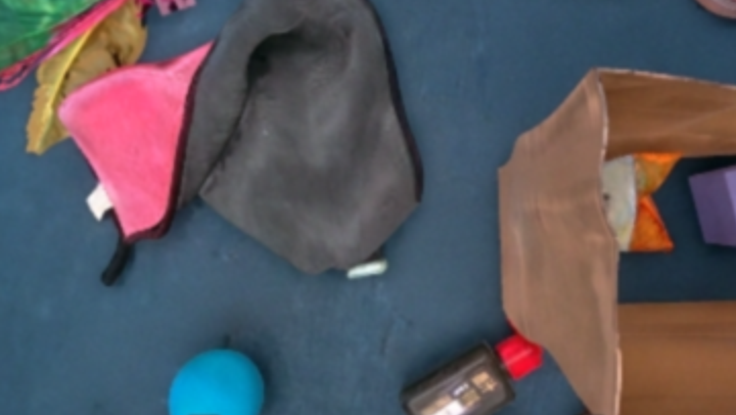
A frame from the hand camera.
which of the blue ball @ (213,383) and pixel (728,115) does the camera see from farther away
blue ball @ (213,383)
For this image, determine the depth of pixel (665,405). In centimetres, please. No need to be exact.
18
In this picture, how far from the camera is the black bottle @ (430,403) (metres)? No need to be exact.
0.38
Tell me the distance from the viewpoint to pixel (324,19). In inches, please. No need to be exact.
16
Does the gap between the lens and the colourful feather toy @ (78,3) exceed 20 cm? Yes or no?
yes
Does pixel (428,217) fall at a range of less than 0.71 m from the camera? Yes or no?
yes
